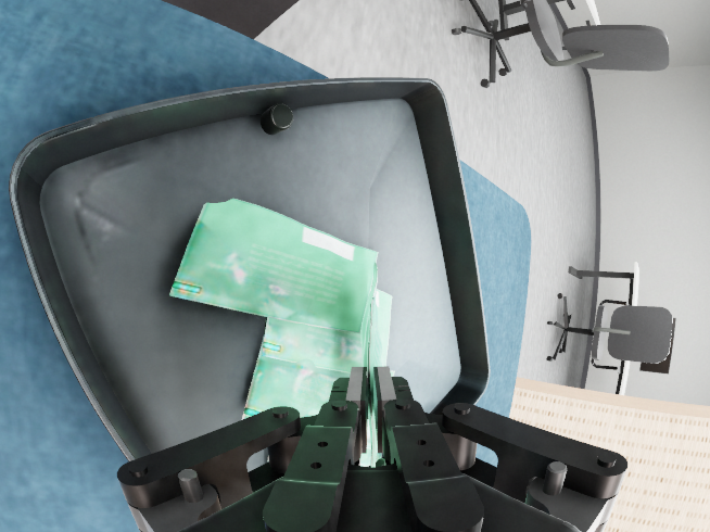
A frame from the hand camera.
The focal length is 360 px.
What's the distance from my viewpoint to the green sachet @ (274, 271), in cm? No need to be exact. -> About 18 cm.
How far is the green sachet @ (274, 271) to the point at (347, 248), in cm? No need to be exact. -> ~6 cm
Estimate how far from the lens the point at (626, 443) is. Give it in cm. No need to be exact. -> Approximately 69 cm.
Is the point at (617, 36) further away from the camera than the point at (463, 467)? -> Yes.
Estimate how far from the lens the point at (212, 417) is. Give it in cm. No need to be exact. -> About 17 cm.
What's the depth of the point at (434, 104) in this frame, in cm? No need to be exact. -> About 25 cm.
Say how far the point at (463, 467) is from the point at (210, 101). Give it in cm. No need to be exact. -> That's roughly 17 cm.
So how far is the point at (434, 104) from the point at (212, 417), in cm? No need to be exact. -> That's roughly 26 cm.
